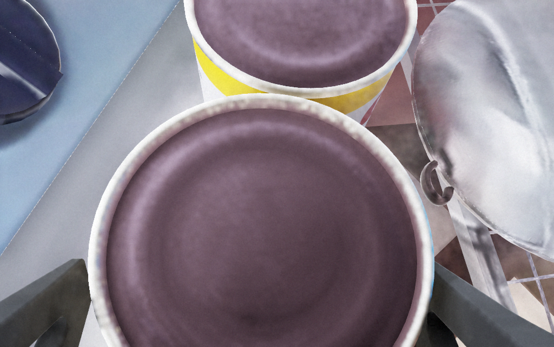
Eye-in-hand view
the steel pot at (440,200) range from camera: 372mm
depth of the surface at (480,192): 374mm
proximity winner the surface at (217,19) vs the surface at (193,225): The surface at (193,225)
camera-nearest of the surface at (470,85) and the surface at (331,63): The surface at (331,63)
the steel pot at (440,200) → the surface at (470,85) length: 114mm
